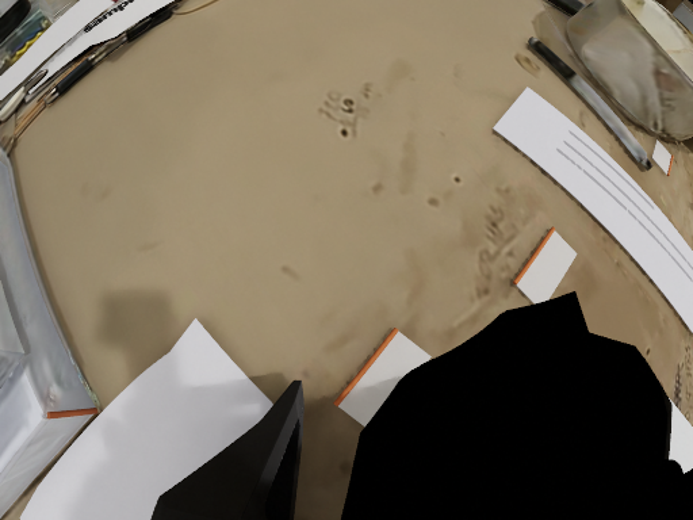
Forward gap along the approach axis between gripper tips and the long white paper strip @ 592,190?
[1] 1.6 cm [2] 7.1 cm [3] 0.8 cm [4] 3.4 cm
2
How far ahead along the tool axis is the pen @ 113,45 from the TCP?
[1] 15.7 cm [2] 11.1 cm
1
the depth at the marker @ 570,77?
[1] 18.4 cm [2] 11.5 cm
1
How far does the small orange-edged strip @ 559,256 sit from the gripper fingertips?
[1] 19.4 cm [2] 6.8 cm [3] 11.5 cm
3
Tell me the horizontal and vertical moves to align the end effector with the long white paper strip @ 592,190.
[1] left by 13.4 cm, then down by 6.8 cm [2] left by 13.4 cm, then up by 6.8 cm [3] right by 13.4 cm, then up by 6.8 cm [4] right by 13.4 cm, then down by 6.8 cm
3
